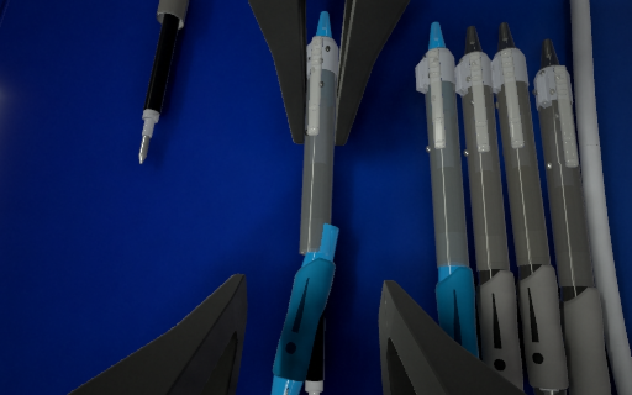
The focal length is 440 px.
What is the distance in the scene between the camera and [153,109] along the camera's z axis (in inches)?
5.88

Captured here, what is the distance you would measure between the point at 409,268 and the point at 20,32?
0.167 metres

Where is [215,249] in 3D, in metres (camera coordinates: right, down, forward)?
(-0.033, 0.017, 0.144)

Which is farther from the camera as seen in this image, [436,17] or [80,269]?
[436,17]

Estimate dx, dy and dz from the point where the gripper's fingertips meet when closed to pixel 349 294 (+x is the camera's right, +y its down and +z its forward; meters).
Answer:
(0.012, 0.005, 0.024)

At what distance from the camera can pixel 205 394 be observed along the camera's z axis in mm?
98

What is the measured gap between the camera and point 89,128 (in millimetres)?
154

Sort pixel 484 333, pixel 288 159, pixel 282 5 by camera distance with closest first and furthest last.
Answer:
pixel 282 5 < pixel 484 333 < pixel 288 159

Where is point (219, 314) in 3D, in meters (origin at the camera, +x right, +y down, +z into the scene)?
(-0.020, 0.024, 0.088)

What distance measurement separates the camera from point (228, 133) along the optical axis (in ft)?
0.510

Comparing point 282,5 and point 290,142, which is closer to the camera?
point 282,5

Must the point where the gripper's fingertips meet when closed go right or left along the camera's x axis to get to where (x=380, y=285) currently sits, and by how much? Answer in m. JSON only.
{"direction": "right", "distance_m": 0.022}

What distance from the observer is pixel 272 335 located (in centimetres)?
13.8

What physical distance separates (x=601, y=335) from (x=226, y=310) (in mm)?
113

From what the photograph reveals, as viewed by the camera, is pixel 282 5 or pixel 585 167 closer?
pixel 282 5

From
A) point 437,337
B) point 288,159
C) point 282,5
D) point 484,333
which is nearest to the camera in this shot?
point 437,337

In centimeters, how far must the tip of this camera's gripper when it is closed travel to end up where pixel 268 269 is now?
3.0

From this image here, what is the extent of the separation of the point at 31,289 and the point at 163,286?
1.65 inches

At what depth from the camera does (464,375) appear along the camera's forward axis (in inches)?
2.72

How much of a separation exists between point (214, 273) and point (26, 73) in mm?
102

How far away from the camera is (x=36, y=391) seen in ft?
0.432

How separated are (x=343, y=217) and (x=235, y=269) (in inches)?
1.58

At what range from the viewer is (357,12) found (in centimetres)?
10.8

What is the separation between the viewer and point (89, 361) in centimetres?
13.4

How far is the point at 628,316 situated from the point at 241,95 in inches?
5.97

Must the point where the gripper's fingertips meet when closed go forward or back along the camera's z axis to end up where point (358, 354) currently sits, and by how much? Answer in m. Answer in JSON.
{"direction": "forward", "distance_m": 0.019}

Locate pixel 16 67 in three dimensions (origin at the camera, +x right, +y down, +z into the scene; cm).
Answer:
(-11.0, -4.8, 16.0)
